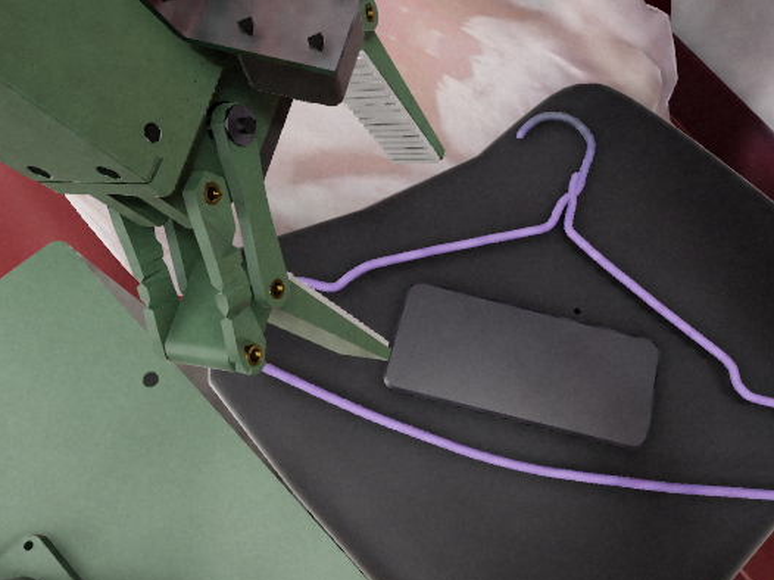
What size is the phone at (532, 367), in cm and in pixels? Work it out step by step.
Real span ≈ 16.2 cm
Edges: (394, 333), (654, 398)
Span in the image = √((654 − 394)² + (398 − 333)²) = 268 px
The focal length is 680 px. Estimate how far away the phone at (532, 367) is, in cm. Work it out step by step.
Distance = focal length × real span ÷ span in the image = 680 × 16.2 ÷ 268 = 41.1 cm
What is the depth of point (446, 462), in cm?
39.8
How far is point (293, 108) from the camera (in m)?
0.510
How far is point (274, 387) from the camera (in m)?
0.404
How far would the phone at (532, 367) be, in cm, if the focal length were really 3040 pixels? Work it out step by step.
Distance = focal length × real span ÷ span in the image = 3040 × 16.2 ÷ 268 = 183.8 cm
